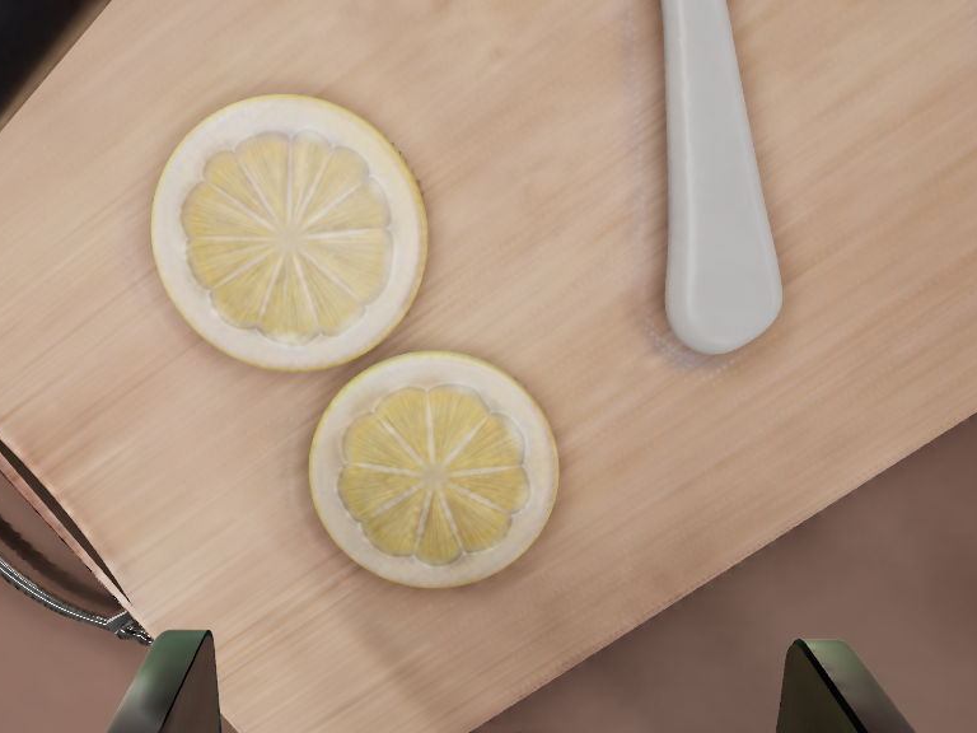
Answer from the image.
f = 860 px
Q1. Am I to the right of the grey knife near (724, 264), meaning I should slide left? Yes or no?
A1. no

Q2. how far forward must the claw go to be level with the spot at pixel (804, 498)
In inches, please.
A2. The spot at pixel (804, 498): 3 inches.

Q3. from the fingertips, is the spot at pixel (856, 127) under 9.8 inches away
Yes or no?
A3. yes

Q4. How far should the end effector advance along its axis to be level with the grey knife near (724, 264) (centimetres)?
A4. 8 centimetres.

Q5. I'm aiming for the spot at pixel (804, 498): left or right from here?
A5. I'm going with right.

